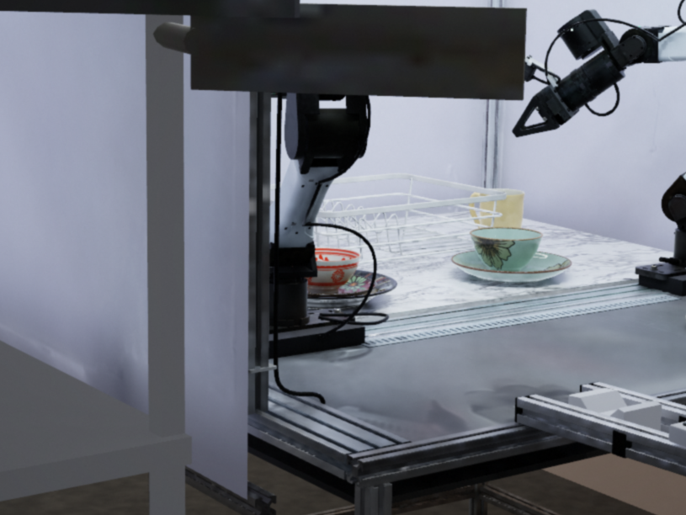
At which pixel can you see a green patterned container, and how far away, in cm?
(496, 254), 263.2 cm

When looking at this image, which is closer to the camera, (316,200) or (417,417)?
(417,417)

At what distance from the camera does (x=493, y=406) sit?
1928 mm

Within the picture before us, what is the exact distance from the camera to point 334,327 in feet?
7.257

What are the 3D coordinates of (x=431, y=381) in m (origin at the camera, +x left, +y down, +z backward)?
(-0.112, 0.158, -2.037)

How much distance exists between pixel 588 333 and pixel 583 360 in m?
0.158

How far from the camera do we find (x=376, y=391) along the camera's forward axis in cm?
198.7

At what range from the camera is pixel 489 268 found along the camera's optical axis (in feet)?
8.792

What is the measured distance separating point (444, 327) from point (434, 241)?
68.8 cm

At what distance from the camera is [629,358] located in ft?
7.107

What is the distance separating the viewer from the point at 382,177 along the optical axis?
118.36 inches

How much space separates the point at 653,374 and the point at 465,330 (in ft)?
1.058

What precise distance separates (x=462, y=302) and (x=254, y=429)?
66.5 cm

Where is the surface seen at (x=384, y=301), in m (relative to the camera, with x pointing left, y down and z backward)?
(-0.064, 0.068, -2.474)

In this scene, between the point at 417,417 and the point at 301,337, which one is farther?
the point at 301,337

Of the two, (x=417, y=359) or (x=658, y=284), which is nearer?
(x=417, y=359)

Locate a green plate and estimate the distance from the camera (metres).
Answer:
(547, 267), 2.707 metres

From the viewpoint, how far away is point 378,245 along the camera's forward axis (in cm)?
264.8

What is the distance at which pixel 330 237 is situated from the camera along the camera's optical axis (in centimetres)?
301.6

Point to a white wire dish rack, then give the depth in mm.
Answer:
[494,195], 2770 mm
